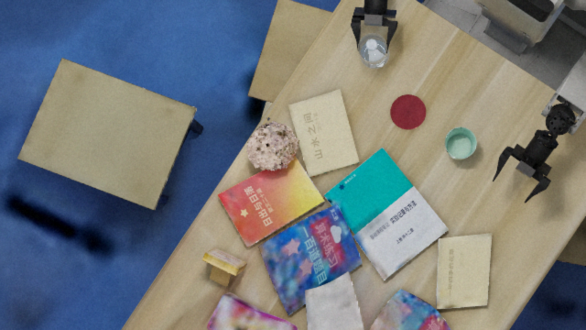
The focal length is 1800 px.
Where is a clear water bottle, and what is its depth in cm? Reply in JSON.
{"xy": [379, 55], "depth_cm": 437.9}
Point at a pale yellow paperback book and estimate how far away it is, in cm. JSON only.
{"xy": [330, 137], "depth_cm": 457.3}
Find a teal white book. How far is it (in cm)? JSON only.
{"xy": [374, 199], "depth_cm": 455.1}
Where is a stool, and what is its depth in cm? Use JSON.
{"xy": [135, 150], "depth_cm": 489.9}
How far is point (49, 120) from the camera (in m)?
4.918
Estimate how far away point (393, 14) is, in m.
4.371
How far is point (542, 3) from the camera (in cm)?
372.5
